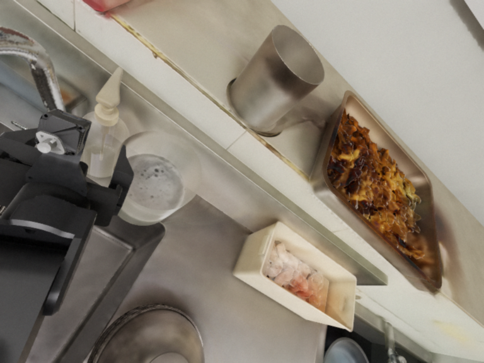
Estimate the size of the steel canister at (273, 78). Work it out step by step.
Actual size ≈ 15.5 cm
Edge pixels: (235, 117), (309, 43)
Size in the image = sqrt((309 - 235)^2 + (117 - 43)^2) = 105 px
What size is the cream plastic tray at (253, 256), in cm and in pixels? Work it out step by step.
Actual size ≈ 29.2 cm
Edge pixels: (245, 241), (354, 307)
Size in the image = sqrt((354 - 245)^2 + (307 - 241)^2) = 127 px
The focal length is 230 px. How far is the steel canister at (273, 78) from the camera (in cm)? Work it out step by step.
Depth = focal length * actual size / size in the image = 230 * 15.5 / 105 = 34.0 cm
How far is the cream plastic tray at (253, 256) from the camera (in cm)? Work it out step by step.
Depth = focal length * actual size / size in the image = 230 * 29.2 / 127 = 52.9 cm
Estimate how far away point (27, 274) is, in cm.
16.2
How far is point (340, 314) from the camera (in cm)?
54.1
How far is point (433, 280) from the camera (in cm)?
43.2
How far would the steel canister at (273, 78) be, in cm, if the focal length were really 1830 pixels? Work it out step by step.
Depth = focal length * actual size / size in the image = 1830 * 15.5 / 105 = 270.1 cm
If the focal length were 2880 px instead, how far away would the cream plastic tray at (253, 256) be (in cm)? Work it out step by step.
Depth = focal length * actual size / size in the image = 2880 * 29.2 / 127 = 662.2 cm
